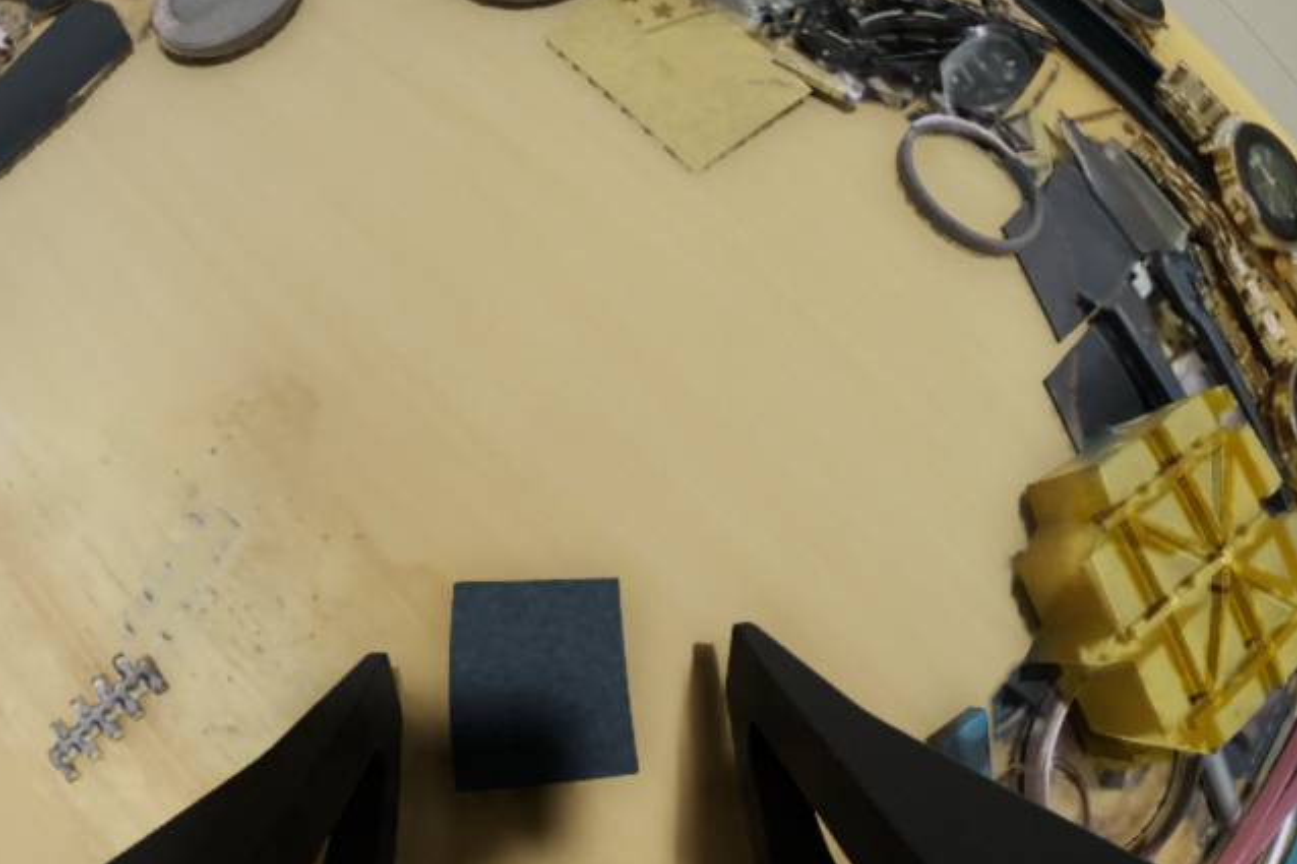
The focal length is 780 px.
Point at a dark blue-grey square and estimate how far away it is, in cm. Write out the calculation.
Location: (505, 645)
Opposite edges: (530, 579), (547, 784)
Size in pixels = √((547 − 530)² + (784 − 579)²) = 206 px
Physical size ≈ 3.5 cm
Depth = focal length × physical size / size in pixels = 780 × 3.5 / 206 = 13.3 cm
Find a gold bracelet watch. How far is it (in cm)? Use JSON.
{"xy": [1228, 169], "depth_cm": 13.8}
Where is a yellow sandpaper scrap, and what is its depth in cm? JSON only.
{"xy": [680, 47], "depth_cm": 15.0}
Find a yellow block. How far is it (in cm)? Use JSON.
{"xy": [1147, 629], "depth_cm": 10.5}
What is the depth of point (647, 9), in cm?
15.1
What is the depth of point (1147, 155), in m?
0.150
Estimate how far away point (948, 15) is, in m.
0.142
